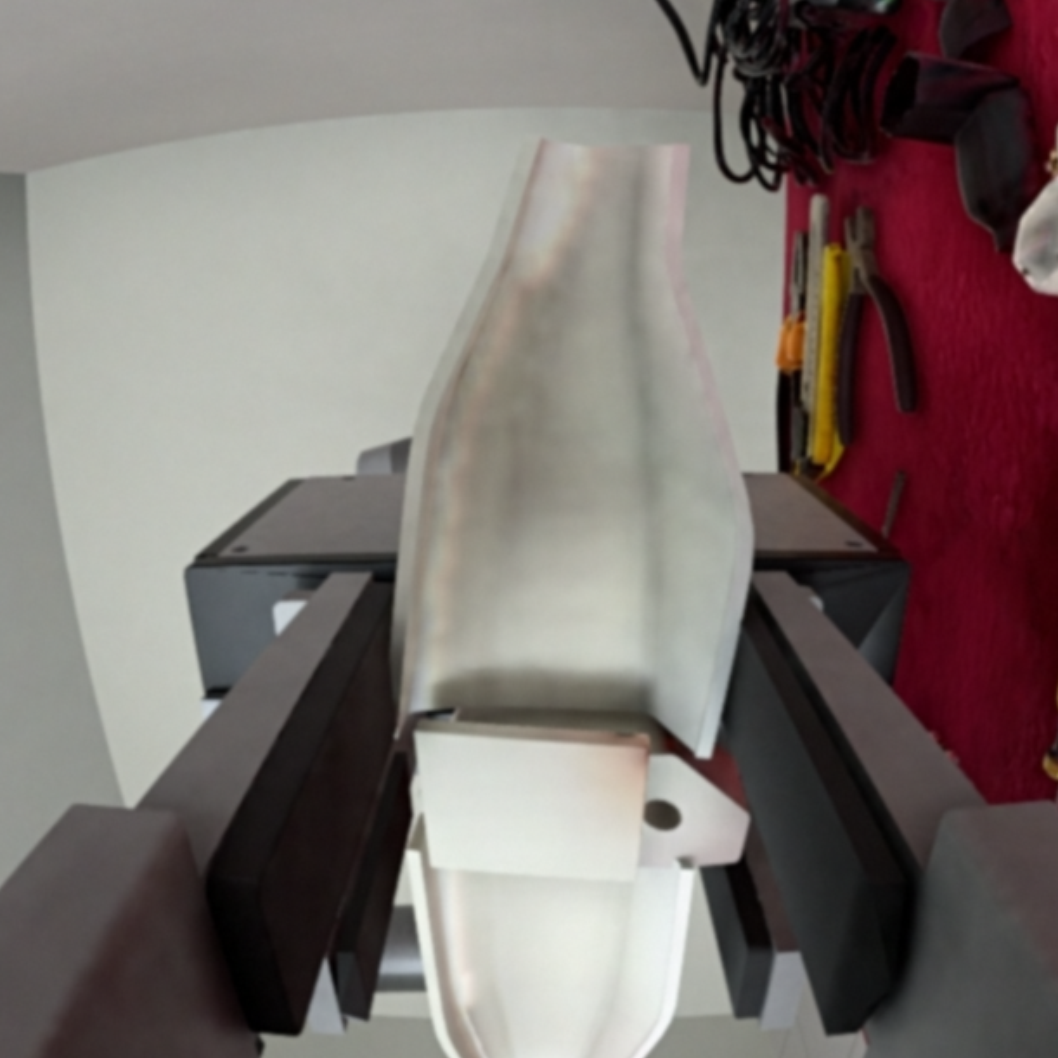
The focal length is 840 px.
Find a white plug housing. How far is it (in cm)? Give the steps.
Position in the image: (575, 838)
Edge pixels: (389, 648), (734, 652)
Apparent size = √((734 - 389)² + (652 - 648)²) = 345 px
Real size ≈ 3.0 cm
Distance = focal length × real size / apparent size = 840 × 3.0 / 345 = 7.3 cm
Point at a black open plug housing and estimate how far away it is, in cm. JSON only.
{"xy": [961, 90], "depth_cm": 20.4}
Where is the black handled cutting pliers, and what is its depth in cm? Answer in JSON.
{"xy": [904, 378], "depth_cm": 30.8}
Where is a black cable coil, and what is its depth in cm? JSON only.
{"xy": [849, 77], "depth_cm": 28.8}
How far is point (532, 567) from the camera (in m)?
0.081
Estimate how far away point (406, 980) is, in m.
0.549
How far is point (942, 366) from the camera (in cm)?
28.7
